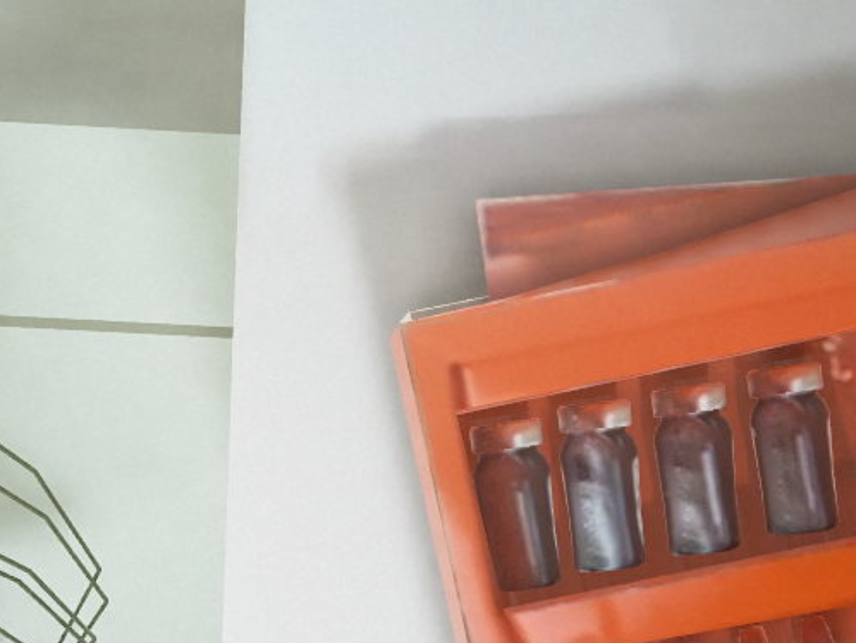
the boxed vial at (x=686, y=461)_width (mm): 22
the boxed vial at (x=686, y=461) longest dimension (mm): 50
